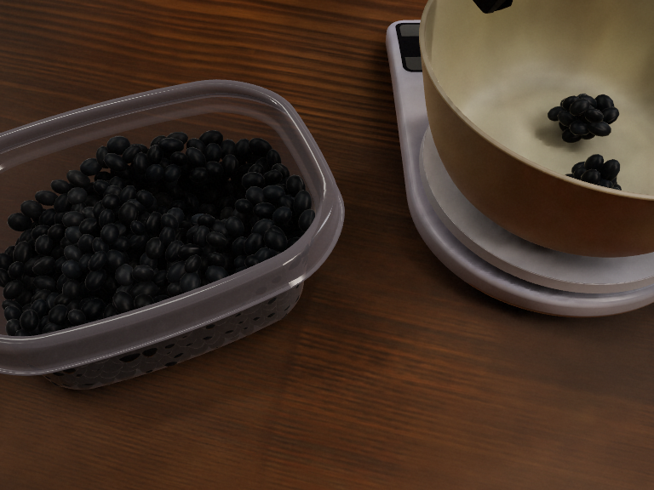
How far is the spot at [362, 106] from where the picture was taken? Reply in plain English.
The image puts the spot at [362, 106] at a depth of 403 millimeters.
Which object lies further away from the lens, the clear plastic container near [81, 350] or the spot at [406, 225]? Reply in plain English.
Between the clear plastic container near [81, 350] and the spot at [406, 225], the object deeper in the scene is the spot at [406, 225].
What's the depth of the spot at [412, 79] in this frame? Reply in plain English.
The spot at [412, 79] sits 382 millimeters from the camera.
